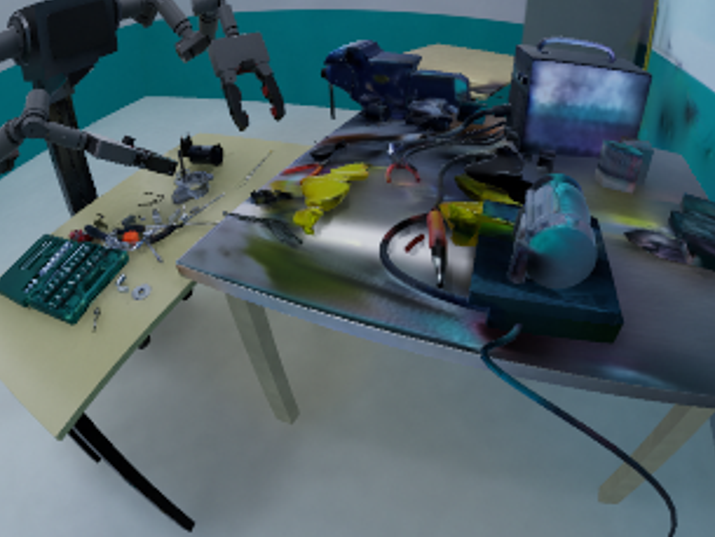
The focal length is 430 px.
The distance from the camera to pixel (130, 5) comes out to one hundred twenty-three centimetres.
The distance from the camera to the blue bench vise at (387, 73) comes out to one hundred forty-six centimetres.
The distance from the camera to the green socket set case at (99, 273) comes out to ninety-four centimetres.
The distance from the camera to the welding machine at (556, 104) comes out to one hundred eight centimetres.
